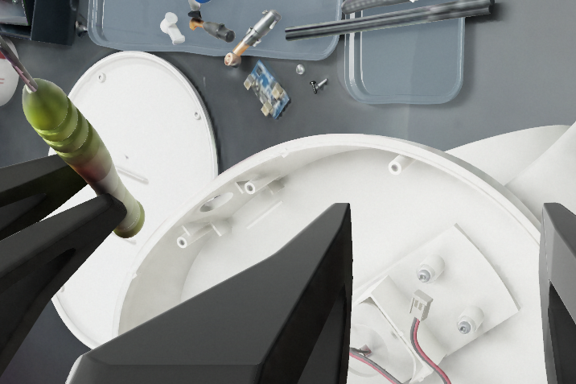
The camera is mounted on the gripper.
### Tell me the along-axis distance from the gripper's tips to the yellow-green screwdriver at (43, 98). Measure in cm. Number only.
4.3

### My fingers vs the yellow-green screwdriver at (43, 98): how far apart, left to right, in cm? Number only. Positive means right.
-7.9

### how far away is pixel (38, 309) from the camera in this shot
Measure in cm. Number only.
28.2

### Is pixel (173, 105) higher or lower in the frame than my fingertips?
higher

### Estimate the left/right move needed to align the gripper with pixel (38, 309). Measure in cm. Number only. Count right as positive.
-10.3

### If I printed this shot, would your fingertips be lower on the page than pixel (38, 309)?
no

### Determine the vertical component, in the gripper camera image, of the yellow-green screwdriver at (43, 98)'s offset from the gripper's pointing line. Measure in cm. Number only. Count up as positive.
0.3

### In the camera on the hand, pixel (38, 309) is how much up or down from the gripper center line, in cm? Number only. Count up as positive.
-7.4

